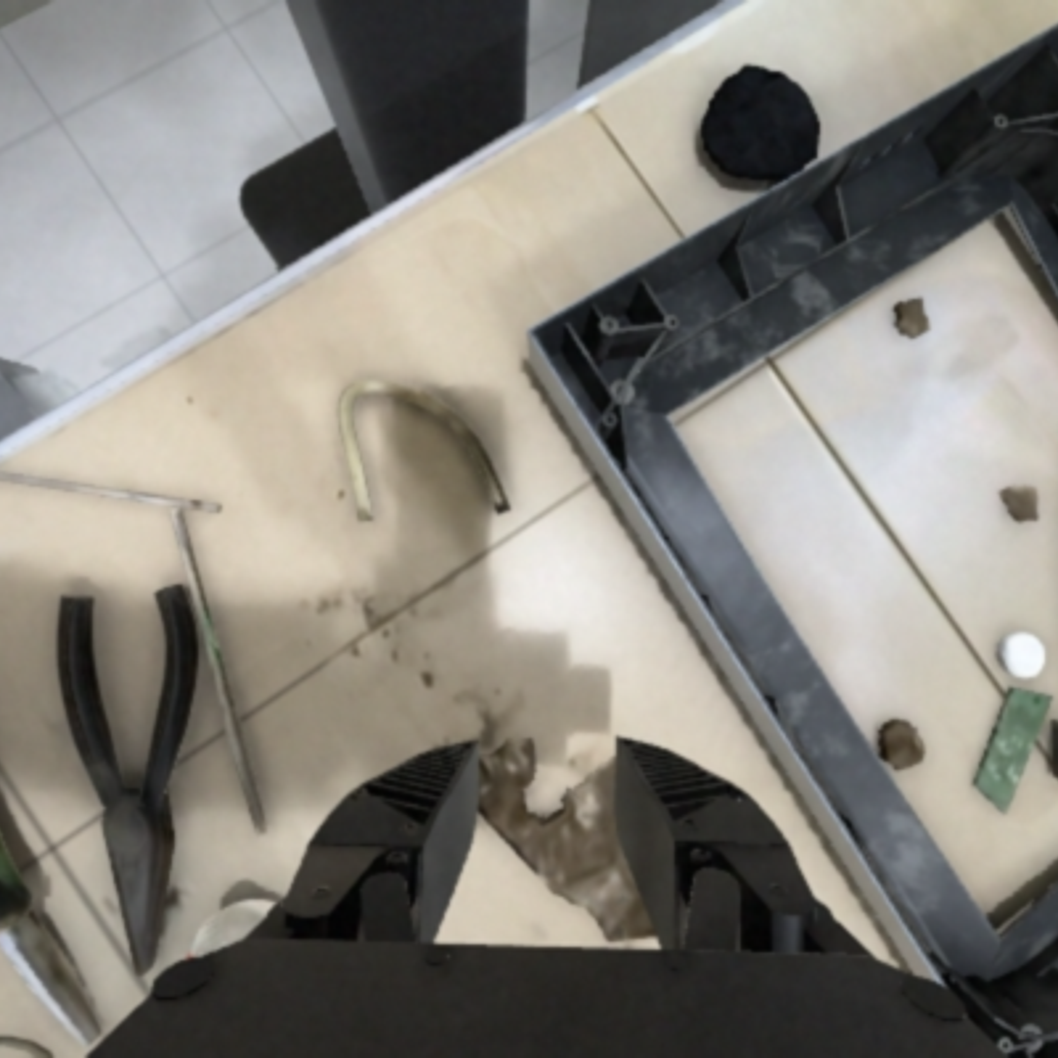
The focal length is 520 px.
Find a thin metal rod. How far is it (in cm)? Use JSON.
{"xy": [231, 707], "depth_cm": 22.7}
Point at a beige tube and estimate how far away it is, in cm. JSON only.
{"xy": [469, 435], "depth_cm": 24.0}
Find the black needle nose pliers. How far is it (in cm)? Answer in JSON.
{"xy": [133, 863], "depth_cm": 21.6}
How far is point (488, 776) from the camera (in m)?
0.233
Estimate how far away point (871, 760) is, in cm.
24.3
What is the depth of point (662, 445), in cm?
24.4
